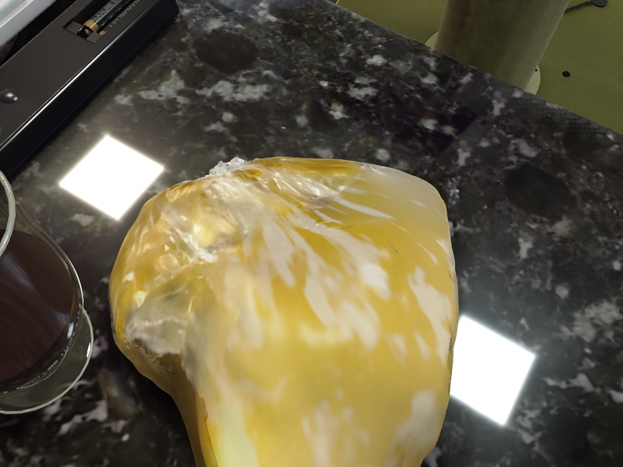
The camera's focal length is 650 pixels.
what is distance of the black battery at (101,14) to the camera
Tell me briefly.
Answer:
I'd say 39.7 cm.
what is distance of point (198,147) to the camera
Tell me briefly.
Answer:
I'd say 36.9 cm.
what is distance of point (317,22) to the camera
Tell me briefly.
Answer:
I'd say 42.5 cm.
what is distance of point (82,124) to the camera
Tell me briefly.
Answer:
I'd say 37.2 cm.
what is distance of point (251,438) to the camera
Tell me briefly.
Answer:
I'd say 24.2 cm.
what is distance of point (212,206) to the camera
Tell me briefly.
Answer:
I'd say 29.3 cm.
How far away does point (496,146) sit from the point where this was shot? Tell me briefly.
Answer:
Somewhere near 38.3 cm.
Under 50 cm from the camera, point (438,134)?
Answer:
Yes
